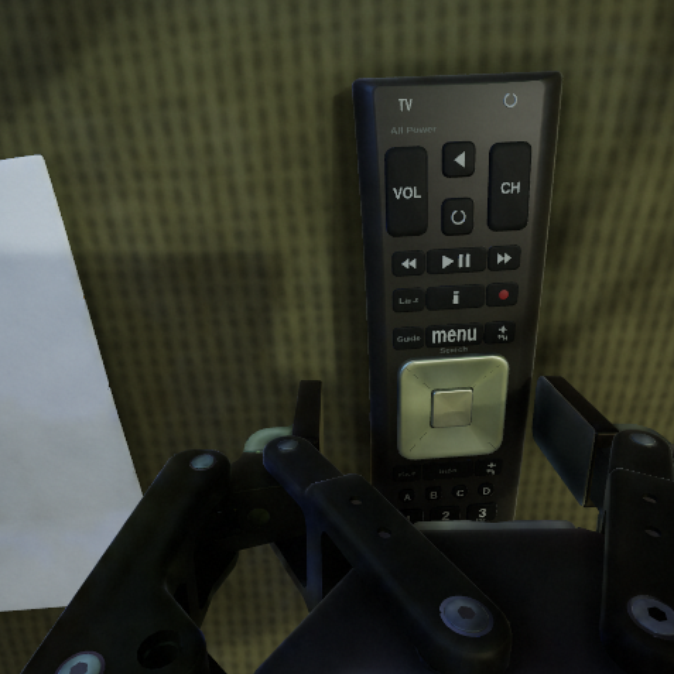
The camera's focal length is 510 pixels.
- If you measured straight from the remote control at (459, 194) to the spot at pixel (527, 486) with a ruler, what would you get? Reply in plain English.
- Roughly 5.0 inches in a straight line.
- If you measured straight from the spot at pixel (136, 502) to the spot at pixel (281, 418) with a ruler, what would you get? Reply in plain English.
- Roughly 2.5 inches in a straight line.
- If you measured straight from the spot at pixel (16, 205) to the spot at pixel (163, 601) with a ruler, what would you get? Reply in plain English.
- Roughly 5.2 inches in a straight line.
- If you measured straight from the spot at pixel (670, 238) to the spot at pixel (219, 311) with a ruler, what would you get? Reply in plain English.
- Roughly 5.8 inches in a straight line.
